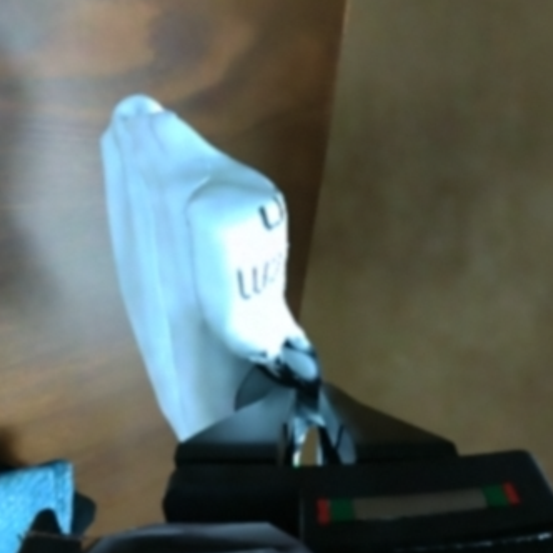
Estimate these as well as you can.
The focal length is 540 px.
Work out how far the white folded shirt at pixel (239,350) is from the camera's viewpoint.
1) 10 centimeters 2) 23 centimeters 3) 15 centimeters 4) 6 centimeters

3

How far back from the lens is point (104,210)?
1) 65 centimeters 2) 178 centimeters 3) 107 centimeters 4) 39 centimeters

4

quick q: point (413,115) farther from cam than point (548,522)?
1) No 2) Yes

2

